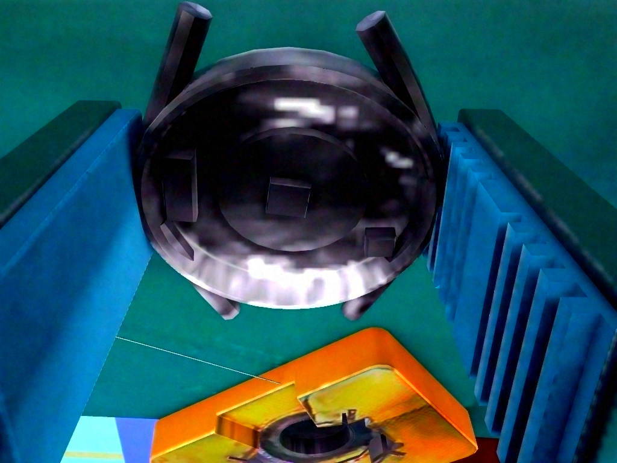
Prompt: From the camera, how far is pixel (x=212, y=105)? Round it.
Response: Roughly 7 centimetres from the viewpoint.

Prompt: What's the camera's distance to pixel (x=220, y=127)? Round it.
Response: That's 8 centimetres.

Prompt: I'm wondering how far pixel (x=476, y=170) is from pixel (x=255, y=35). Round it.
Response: Close to 7 centimetres.

